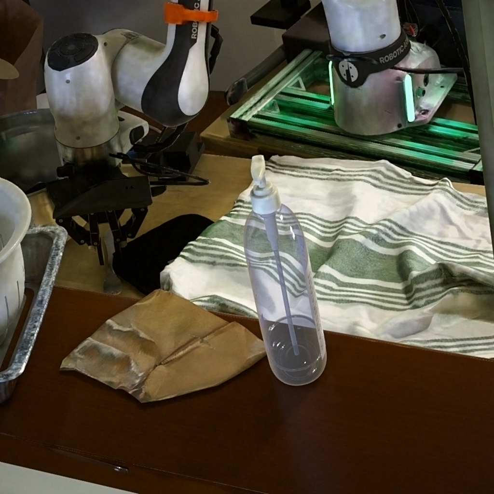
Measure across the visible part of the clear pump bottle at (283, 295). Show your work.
Physical size ≈ 6.6 cm
Endpoints: (254, 302), (315, 289)
Apparent size = √((315 - 254)² + (302 - 289)²) = 62 px
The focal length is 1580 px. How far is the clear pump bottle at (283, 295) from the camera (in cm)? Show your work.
Distance = focal length · physical size / apparent size = 1580 · 6.6 / 62 = 168.2 cm
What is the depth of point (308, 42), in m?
2.756
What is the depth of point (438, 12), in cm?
258.2
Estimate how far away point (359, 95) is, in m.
2.456
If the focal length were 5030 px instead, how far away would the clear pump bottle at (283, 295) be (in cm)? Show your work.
Distance = focal length · physical size / apparent size = 5030 · 6.6 / 62 = 535.5 cm
